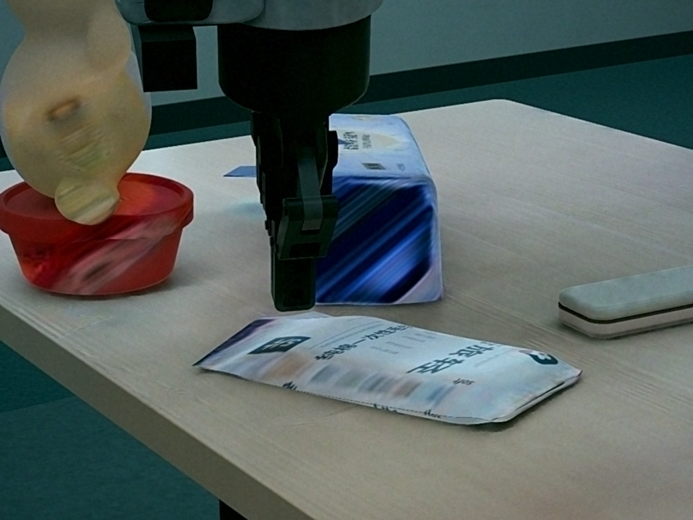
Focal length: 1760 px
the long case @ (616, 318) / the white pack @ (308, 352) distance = 182 mm.
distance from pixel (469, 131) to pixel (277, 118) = 667 mm.
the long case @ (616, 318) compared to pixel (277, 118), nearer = Pixel (277, 118).
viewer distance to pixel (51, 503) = 2557 mm.
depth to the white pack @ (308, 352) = 937 mm.
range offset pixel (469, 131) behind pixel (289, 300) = 593 mm.
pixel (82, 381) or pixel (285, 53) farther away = Pixel (82, 381).
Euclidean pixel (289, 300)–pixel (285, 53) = 152 mm.
